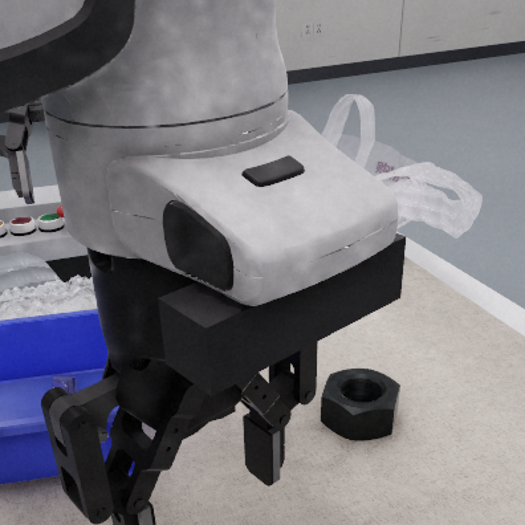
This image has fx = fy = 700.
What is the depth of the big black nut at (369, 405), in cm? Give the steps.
True span ≈ 5.6 cm
Edge pixels: (321, 405), (397, 405)
Apparent span = 397 - 321 = 76 px
Distance from the camera = focal length × true span / apparent span = 700 × 5.6 / 76 = 51.6 cm
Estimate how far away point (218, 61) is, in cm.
21.6
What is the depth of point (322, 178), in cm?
22.6
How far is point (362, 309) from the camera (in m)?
0.251
